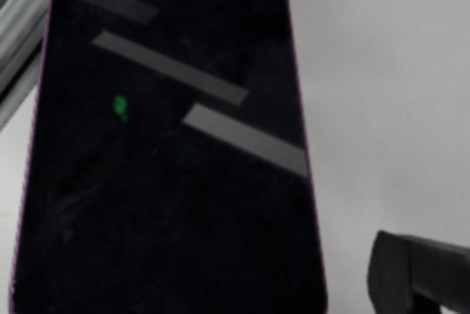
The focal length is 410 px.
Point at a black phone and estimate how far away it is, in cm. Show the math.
Position in the image: (128, 60)
Opposite edges: (31, 124), (304, 124)
Apparent span = 304 - 31 = 273 px
True span: about 7.1 cm
Distance = focal length * true span / apparent span = 410 * 7.1 / 273 = 10.7 cm
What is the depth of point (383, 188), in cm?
22.1
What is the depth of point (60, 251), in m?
0.093
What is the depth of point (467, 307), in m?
0.065
